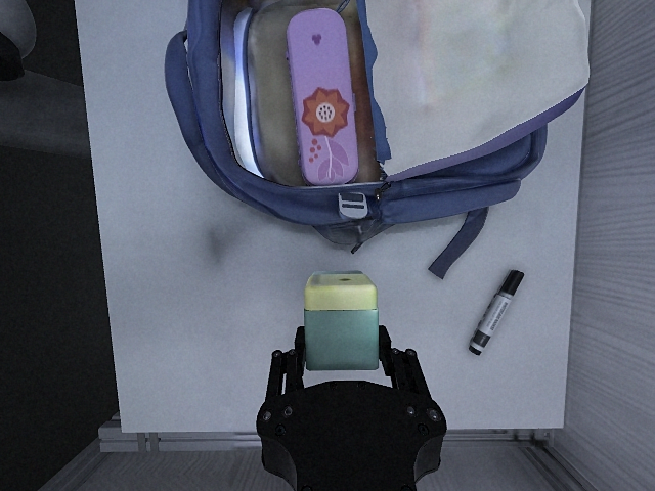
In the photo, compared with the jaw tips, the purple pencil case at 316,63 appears higher.
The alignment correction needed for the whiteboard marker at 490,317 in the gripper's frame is 238 mm right and 77 mm down.
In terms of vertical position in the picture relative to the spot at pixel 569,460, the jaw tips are further up.
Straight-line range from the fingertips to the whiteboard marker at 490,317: 285 mm.
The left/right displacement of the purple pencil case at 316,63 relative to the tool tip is 27 mm left.
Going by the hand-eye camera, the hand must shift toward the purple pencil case up.
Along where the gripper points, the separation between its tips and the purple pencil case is 177 mm.
